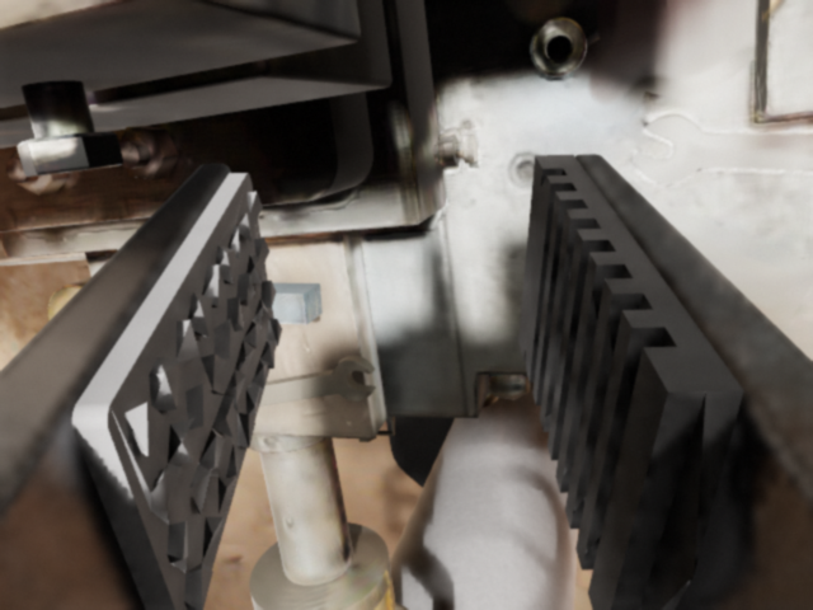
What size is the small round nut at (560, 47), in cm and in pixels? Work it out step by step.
Physical size: about 1.9 cm
Edges: (530, 47), (586, 47)
Size in the image = 586 - 530 = 56 px
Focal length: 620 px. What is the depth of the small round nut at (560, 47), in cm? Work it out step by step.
Distance from the camera = focal length * physical size / size in the image = 620 * 1.9 / 56 = 21.0 cm
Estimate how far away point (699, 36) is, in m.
0.208
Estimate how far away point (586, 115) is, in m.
0.225
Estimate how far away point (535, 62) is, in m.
0.217
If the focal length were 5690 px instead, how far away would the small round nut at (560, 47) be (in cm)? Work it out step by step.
Distance from the camera = focal length * physical size / size in the image = 5690 * 1.9 / 56 = 193.1 cm
